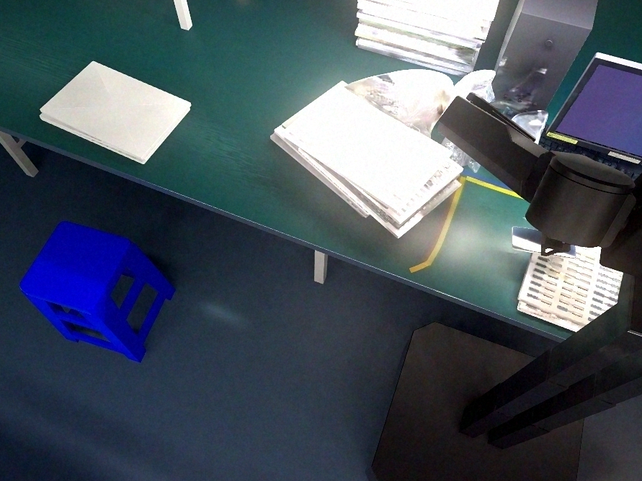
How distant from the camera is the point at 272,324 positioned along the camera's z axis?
6.576 ft

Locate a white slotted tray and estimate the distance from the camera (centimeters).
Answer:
(540, 312), 124.5 centimeters

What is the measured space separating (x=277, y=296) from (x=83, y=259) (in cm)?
77.2

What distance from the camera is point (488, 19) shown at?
148.8cm

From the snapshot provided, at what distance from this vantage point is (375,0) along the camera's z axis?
1563mm

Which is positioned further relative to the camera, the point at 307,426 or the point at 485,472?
the point at 307,426

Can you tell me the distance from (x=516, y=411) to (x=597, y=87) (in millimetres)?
840

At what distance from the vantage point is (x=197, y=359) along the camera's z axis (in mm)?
1924

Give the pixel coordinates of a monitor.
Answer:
[631,105]

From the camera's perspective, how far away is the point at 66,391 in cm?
185.2

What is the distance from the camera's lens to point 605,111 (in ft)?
4.301

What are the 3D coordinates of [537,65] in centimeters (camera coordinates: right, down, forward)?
(62.0, -50.3, 143.8)

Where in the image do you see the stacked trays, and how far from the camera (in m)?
(348, 124), 1.397 m

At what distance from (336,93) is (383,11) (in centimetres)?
35.2

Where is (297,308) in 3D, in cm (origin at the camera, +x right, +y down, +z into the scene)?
(-10.0, 28.5, 204.1)

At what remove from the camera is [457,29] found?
154.4 centimetres

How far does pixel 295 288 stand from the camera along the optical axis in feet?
6.848

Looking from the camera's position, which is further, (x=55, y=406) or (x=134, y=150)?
(x=55, y=406)

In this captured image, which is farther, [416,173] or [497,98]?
[497,98]

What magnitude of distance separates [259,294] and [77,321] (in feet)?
2.298
